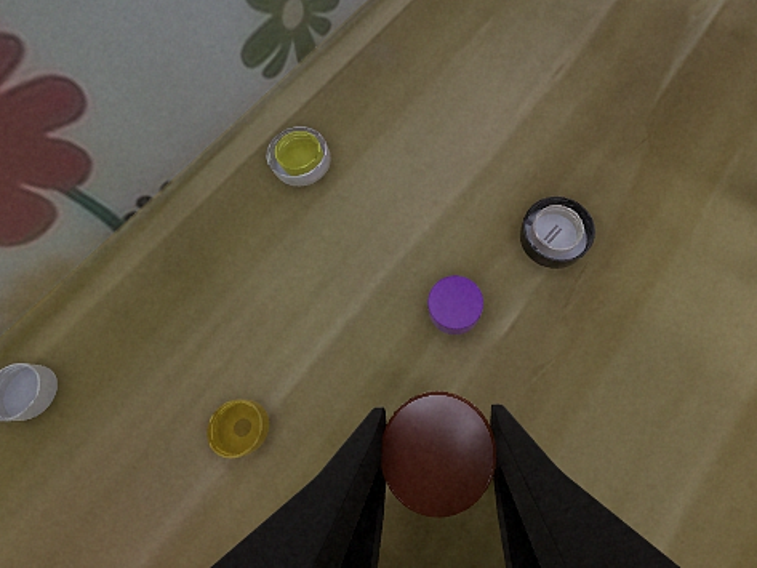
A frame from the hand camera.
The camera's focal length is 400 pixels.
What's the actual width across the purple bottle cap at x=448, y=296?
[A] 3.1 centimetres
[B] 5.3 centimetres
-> A
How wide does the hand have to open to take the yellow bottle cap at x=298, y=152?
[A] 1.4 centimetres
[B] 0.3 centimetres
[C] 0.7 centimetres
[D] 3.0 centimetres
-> D
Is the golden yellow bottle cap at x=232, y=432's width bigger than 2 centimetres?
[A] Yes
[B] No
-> A
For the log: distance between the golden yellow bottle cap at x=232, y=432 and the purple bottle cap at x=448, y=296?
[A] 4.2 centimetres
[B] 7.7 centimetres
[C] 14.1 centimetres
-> C
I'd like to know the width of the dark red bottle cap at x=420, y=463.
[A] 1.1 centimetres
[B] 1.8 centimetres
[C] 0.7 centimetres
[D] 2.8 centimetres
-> D
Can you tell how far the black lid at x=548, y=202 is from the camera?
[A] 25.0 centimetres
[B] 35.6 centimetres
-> A
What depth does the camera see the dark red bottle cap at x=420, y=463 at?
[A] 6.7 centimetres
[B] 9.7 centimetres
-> B
